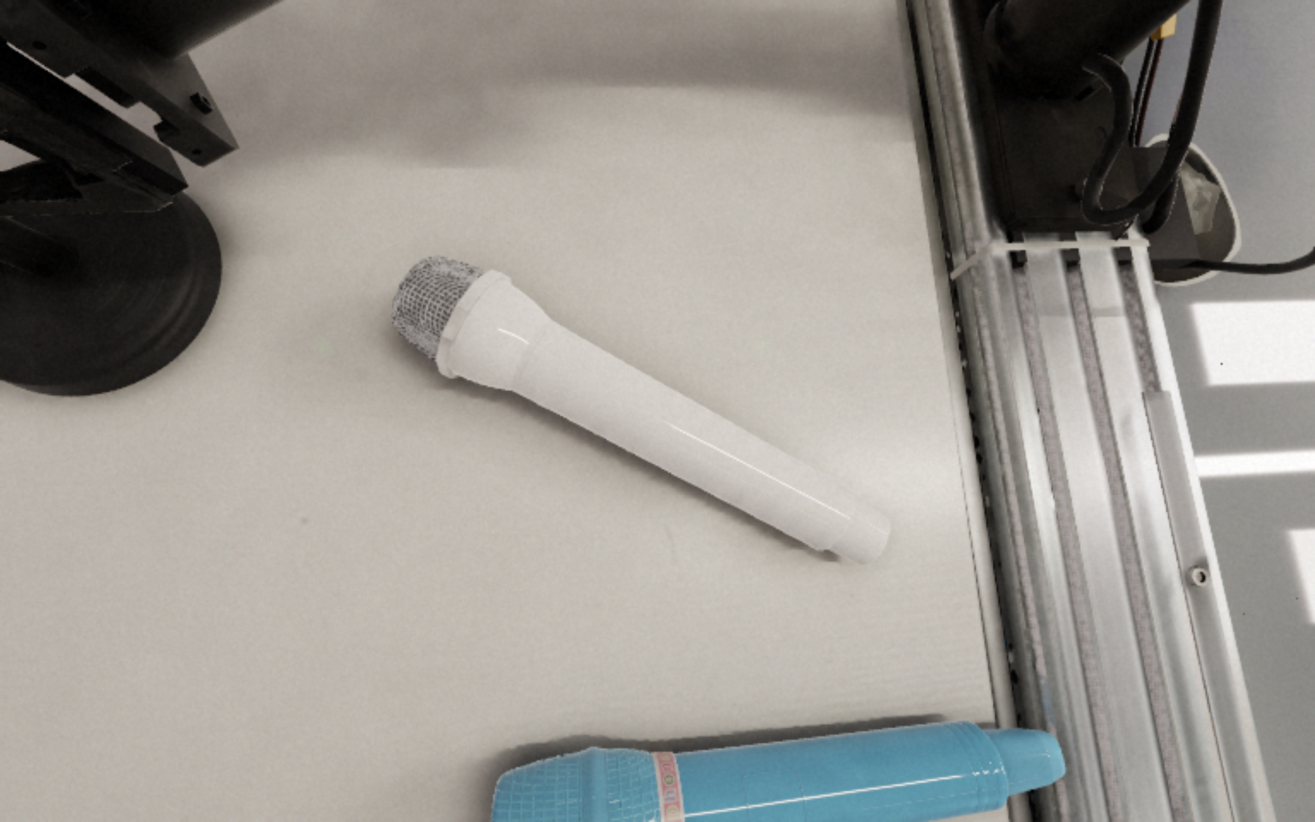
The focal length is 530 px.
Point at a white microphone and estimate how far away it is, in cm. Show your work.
Position in the image: (505, 334)
Edges: (398, 289), (886, 517)
Apparent span = √((886 - 398)² + (517 - 289)²) = 539 px
Physical span ≈ 22.8 cm
Distance from the camera = focal length · physical span / apparent span = 530 · 22.8 / 539 = 22.4 cm
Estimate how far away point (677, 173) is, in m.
0.28
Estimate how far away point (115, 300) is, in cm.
22.8
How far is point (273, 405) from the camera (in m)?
0.24
